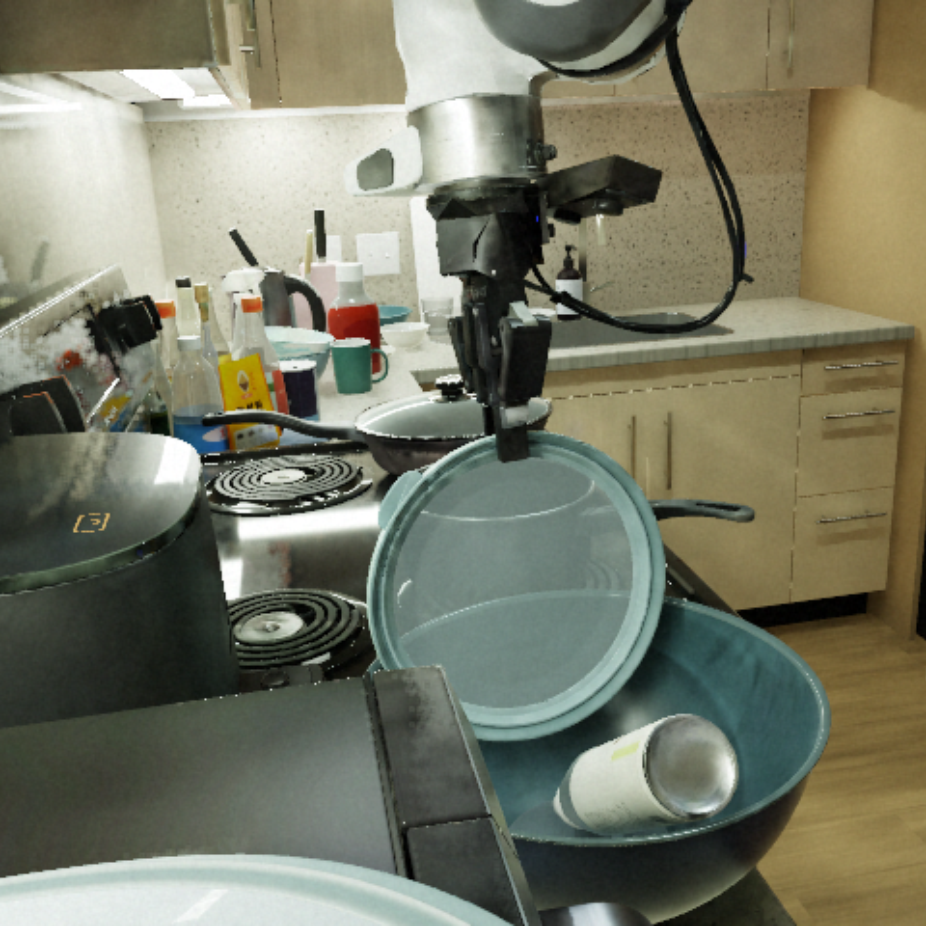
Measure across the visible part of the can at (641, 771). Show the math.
True span: about 5.1 cm
Opposite edges: (632, 733), (656, 827)
Span in pixels = sqrt((656 - 632)^2 + (827 - 733)^2) = 97 px
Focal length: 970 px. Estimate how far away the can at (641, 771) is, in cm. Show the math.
Distance = focal length * true span / span in pixels = 970 * 5.1 / 97 = 51.0 cm
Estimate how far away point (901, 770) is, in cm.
212.2
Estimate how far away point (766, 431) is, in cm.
251.0
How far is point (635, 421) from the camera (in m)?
2.393
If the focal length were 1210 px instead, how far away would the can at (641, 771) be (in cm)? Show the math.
Distance = focal length * true span / span in pixels = 1210 * 5.1 / 97 = 63.6 cm
